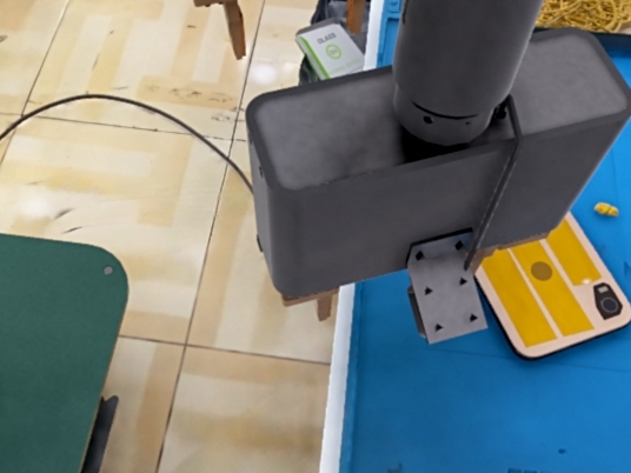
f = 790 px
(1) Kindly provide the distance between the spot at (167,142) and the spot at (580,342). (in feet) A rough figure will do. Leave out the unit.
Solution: 4
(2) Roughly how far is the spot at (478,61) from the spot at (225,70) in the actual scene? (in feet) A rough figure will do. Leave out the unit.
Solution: 4
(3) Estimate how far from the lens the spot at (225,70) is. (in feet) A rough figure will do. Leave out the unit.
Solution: 5
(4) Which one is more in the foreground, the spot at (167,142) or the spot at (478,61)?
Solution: spot at (478,61)
